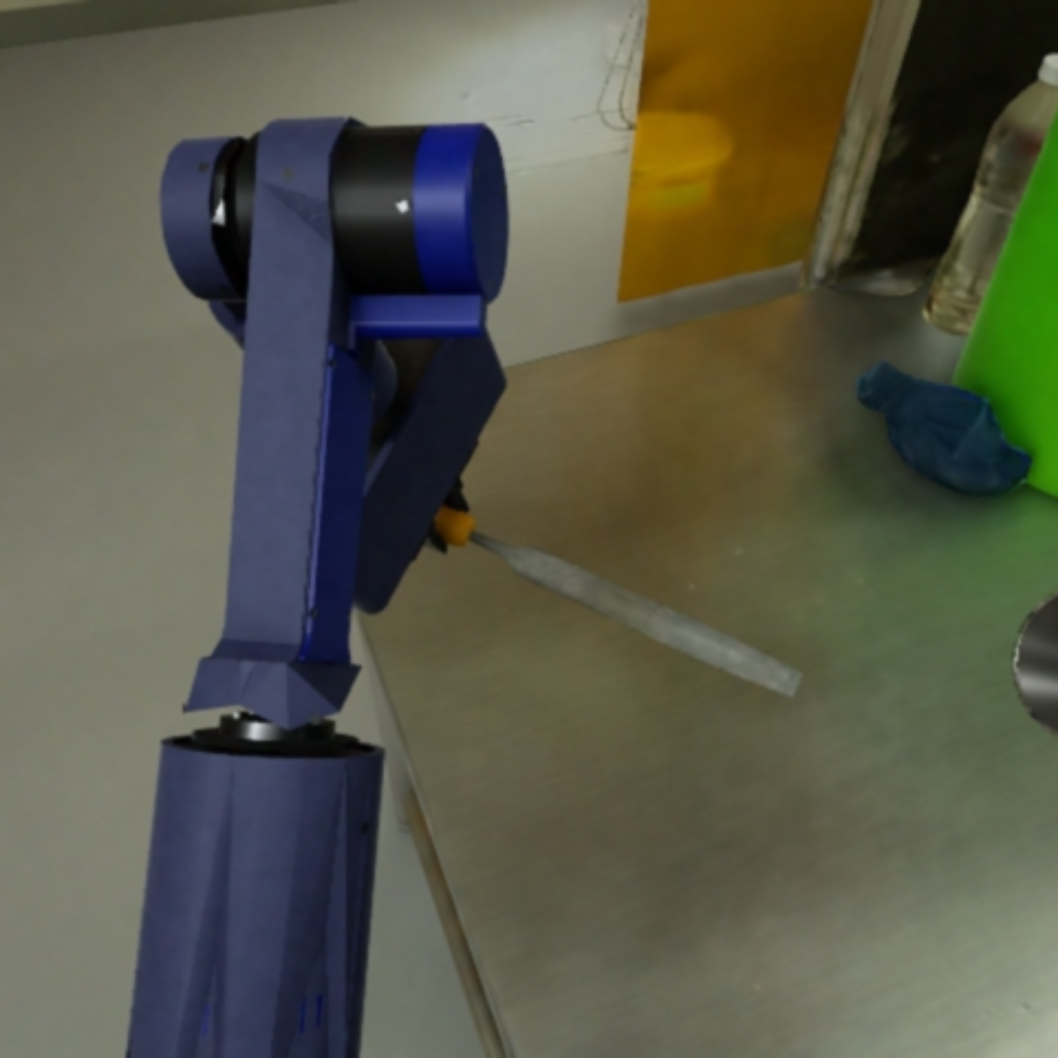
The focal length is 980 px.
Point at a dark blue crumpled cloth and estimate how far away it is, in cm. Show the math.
Position in the image: (975, 446)
Edge pixels: (862, 402), (1028, 468)
Size in pixels = sqrt((1028 - 862)^2 + (468 - 402)^2) = 179 px
True size: about 16.0 cm
Distance = focal length * true size / size in pixels = 980 * 16.0 / 179 = 87.6 cm
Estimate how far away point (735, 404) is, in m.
0.935
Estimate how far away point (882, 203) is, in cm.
101.6
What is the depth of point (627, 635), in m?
0.759
